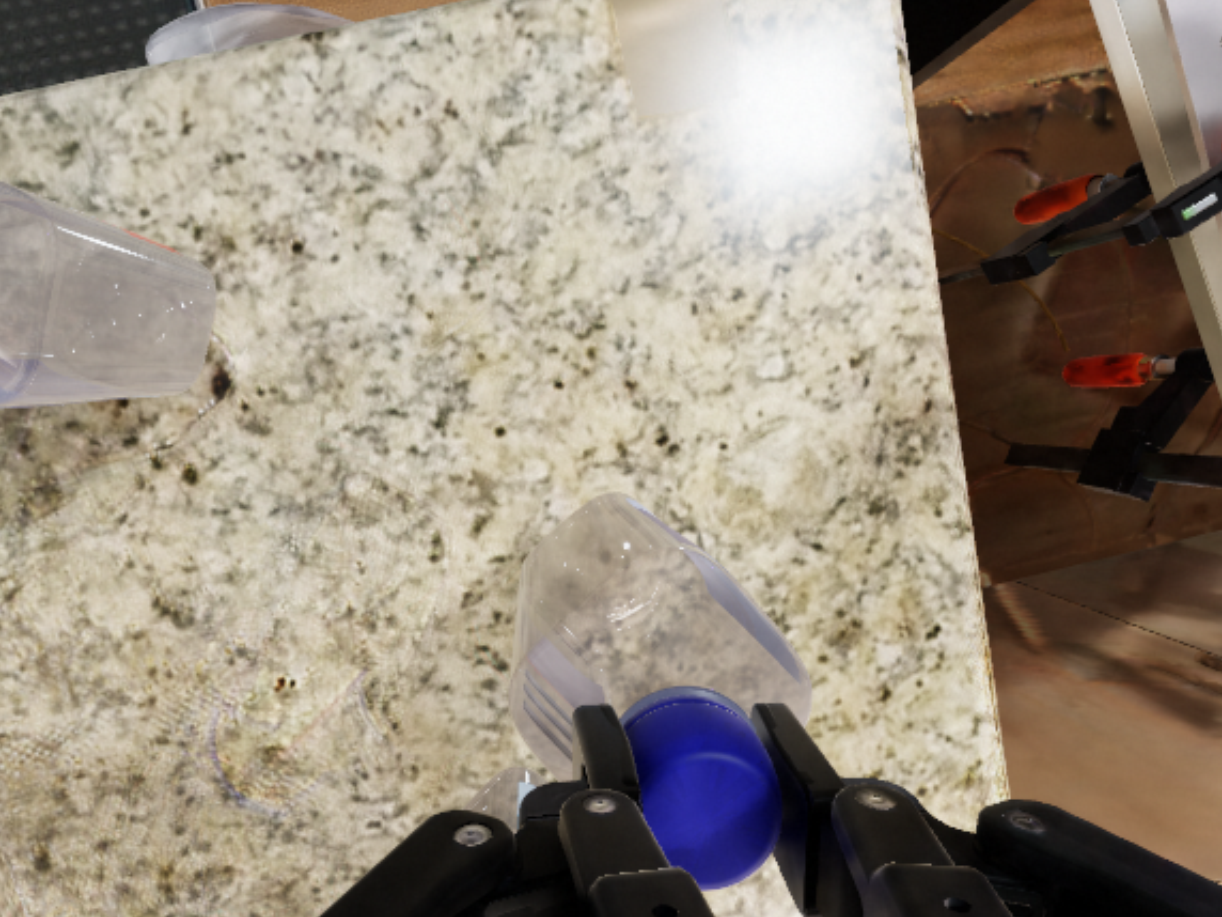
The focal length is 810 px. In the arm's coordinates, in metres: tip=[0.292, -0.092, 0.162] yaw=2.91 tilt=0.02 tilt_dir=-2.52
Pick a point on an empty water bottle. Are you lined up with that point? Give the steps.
Empty water bottle: at (88, 296)
Where the gripper would land: (600, 580)
Gap right in the picture ≈ -0.159 m
Gap up in the picture ≈ 0.097 m
Picture right, in the arm's axes = (cos(yaw), sin(yaw)) = (cos(2.91), sin(2.91)) = (-0.973, 0.230)
Picture up, in the arm's axes = (-sin(yaw), cos(yaw)) = (-0.230, -0.973)
Move = gap right * picture right + gap up * picture up = -0.159 * (-0.973, 0.230) + 0.097 * (-0.230, -0.973) = (0.132, -0.131) m
New position = tip + move = (0.292, -0.092) + (0.132, -0.131) = (0.424, -0.223) m
Distance to move = sqrt(0.132^2 + (-0.131)^2) = 0.186 m
Lined up (within 0.02 m)? 0.186 >= 0.02, so no
